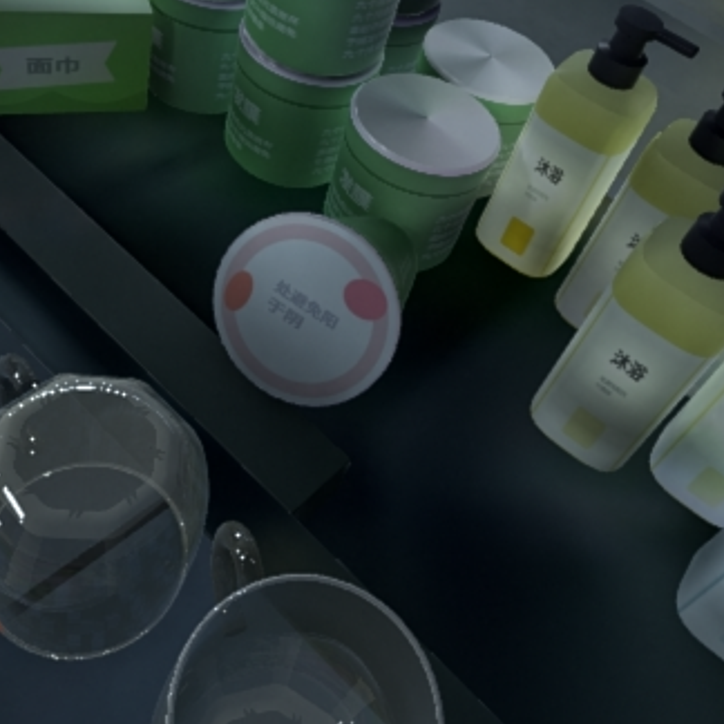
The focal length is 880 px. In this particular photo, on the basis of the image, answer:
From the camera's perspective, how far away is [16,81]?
1.802ft

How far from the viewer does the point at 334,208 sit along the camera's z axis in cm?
55.4

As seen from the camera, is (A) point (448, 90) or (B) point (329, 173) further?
(B) point (329, 173)

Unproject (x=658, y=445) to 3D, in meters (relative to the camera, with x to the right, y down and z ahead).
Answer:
(0.169, 0.046, 0.518)

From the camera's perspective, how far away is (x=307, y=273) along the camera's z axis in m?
0.42

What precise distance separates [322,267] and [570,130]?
190 millimetres

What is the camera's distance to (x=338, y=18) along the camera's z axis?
1.580 ft

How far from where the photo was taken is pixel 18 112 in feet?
1.87

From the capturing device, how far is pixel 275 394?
444 millimetres

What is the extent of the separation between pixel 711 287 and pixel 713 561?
13.6cm

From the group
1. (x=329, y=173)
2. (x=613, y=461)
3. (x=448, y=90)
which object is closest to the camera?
(x=613, y=461)

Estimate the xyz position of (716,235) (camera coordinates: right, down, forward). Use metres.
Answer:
(0.162, -0.059, 0.401)

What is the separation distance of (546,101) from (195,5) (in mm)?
232

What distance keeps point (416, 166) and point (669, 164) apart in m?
0.14

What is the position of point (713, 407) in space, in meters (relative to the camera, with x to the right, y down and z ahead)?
(0.181, 0.021, 0.463)

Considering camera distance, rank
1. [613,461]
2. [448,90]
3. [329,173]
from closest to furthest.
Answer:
[613,461], [448,90], [329,173]

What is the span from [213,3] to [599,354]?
32.5 cm

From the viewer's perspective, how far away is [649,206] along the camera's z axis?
0.49 m

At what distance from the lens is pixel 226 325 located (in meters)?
0.44

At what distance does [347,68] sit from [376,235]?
0.423 feet

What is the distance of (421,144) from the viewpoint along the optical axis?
0.50 meters
